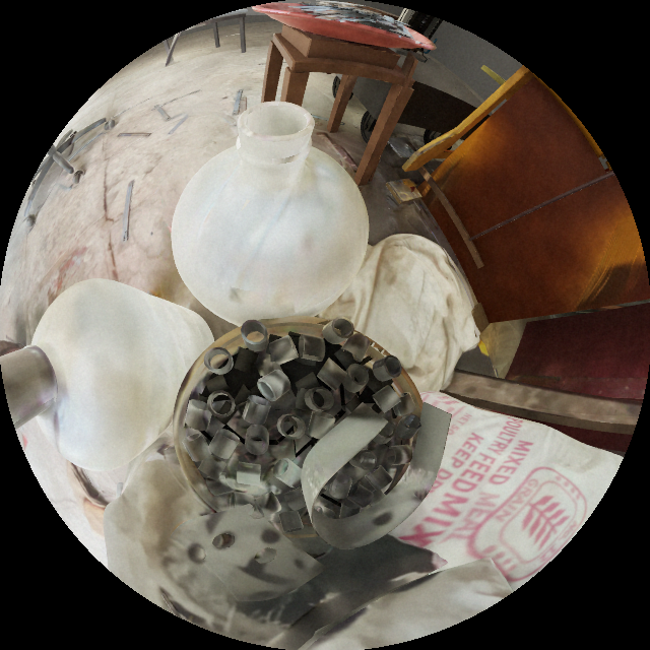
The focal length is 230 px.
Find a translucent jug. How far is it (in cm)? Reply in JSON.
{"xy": [295, 250], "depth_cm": 19.5}
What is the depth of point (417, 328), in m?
0.615
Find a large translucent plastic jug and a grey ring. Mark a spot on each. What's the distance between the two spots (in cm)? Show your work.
Large translucent plastic jug: at (117, 335), depth ≈ 18.1 cm
Grey ring: at (278, 380), depth ≈ 21.3 cm
Offset across the image ≈ 19.8 cm
Depth offset = 21.3 - 18.1 = 3.2 cm
Distance = √(offset across the image² + depth offset²) = √(19.8² + 3.2²) = 20.1 cm
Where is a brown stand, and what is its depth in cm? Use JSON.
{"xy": [372, 151], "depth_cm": 50.6}
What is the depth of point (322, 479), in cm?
14.8
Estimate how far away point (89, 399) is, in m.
0.140
